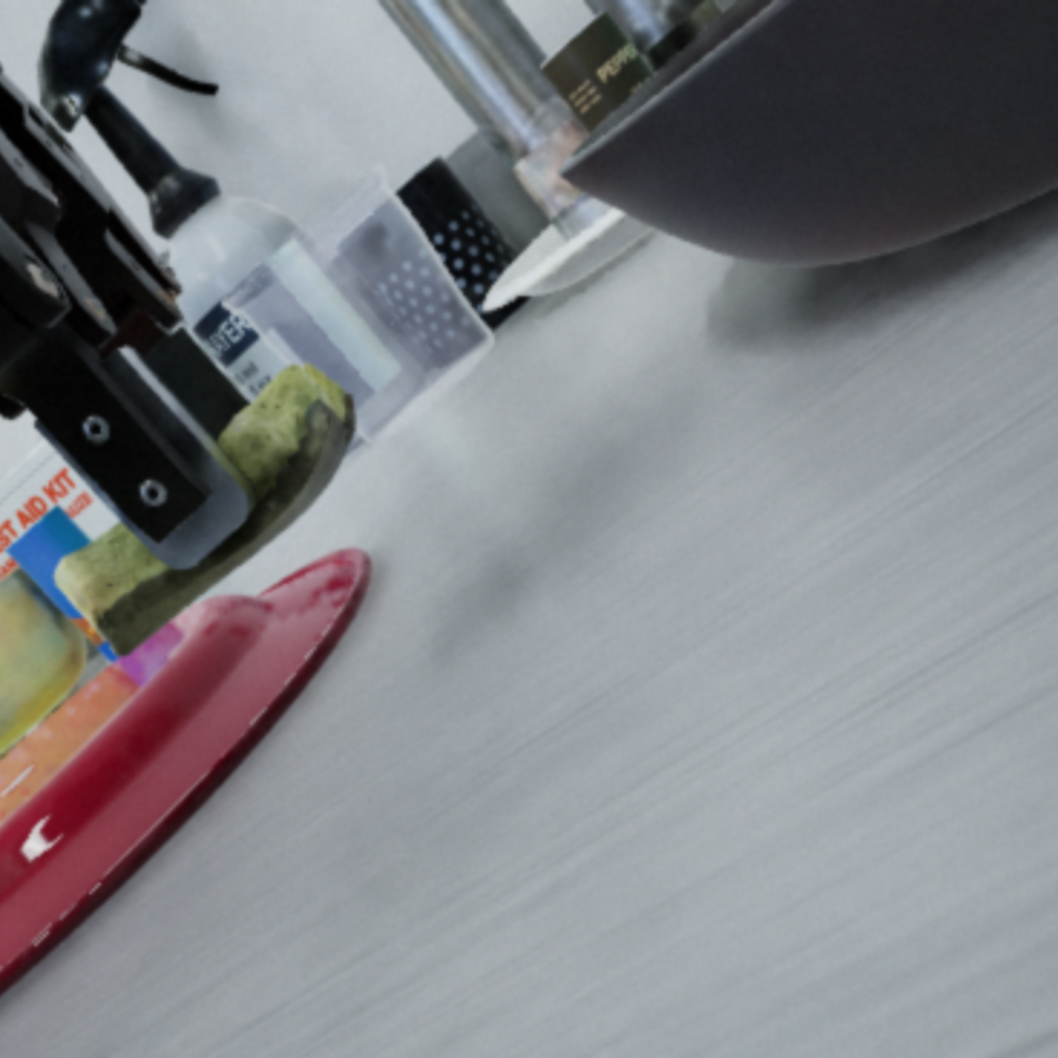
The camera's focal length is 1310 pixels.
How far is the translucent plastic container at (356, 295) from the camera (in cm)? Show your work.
Physical size: about 11.2 cm
Opposite edges: (296, 227), (443, 393)
Apparent size = sqrt((443 - 296)^2 + (393 - 227)^2) = 222 px
Distance from the camera = focal length * physical size / apparent size = 1310 * 11.2 / 222 = 66.1 cm
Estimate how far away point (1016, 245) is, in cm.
22.8
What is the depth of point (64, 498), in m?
0.860
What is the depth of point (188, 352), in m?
0.282
